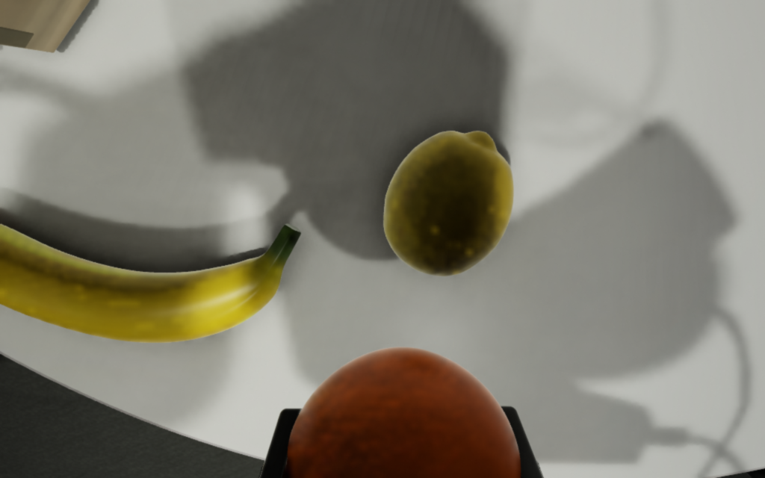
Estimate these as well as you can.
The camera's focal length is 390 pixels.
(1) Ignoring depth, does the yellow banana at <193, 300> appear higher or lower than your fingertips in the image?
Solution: higher
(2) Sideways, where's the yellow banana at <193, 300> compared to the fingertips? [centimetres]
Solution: left: 9.4 centimetres
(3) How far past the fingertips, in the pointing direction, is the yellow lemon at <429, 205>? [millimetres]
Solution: about 27 millimetres
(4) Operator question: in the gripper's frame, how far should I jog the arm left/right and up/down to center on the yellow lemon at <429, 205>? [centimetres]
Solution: right: 1.2 centimetres; up: 7.1 centimetres
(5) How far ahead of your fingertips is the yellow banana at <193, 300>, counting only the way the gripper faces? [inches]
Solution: about 1.9 inches
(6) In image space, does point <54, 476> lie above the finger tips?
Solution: no
